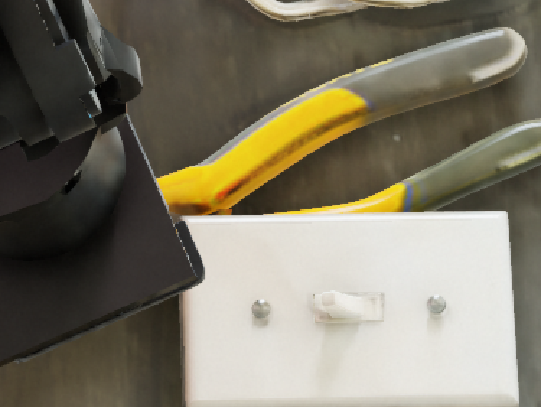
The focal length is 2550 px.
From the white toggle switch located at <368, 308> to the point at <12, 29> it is eleven inches.
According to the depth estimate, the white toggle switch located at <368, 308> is thirty-five inches from the camera.
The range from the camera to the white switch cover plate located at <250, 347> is thirty-four inches.
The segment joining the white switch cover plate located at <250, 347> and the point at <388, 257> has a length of two inches.
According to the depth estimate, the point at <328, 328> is thirty-four inches from the camera.
